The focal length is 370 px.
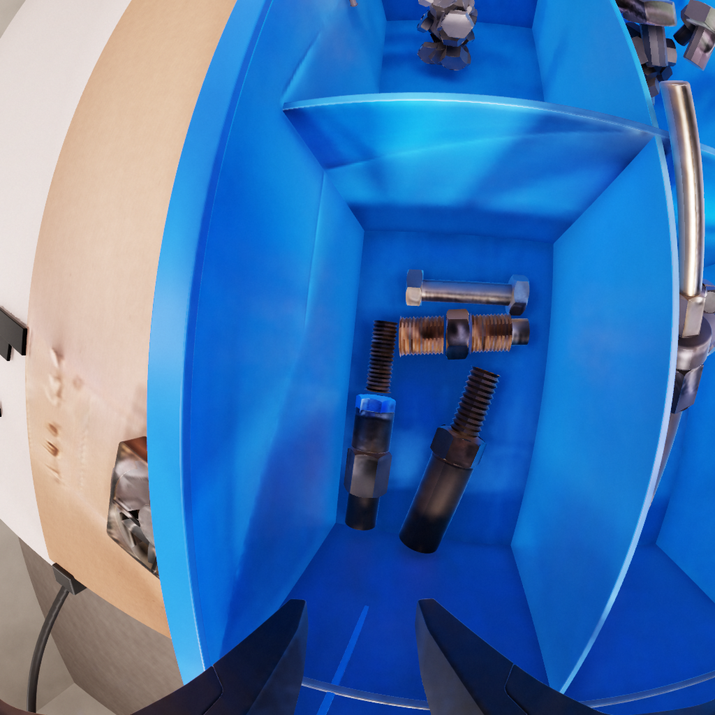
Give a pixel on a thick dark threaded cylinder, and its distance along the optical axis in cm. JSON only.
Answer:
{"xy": [453, 450], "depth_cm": 16.2}

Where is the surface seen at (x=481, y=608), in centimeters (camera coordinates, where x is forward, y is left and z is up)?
(12.4, -5.2, -10.5)

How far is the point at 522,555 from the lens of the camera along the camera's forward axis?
152 mm

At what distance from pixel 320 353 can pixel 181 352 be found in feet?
0.27

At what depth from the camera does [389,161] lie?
11.2 centimetres

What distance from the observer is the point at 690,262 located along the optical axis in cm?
7.2

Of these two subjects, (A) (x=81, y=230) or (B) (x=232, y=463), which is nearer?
(B) (x=232, y=463)

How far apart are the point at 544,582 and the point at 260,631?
0.372 ft

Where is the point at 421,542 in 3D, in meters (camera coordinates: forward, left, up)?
(0.166, -0.032, -0.092)

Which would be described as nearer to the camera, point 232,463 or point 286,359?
point 232,463

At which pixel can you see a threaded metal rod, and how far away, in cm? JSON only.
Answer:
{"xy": [362, 499], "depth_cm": 17.7}

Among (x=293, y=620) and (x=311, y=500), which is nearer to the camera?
(x=293, y=620)

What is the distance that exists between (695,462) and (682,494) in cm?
2.1

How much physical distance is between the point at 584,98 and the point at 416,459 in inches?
7.64

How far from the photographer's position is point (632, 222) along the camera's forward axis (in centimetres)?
8.4

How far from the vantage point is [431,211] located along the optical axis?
0.16 metres

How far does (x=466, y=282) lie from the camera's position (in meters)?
0.17

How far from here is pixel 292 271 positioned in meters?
0.11

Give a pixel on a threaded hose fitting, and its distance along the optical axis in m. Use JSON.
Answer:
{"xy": [458, 333], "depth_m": 0.165}

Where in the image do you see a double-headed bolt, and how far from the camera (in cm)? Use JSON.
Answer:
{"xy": [498, 292], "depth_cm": 16.6}

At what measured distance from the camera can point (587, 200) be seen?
4.49 inches
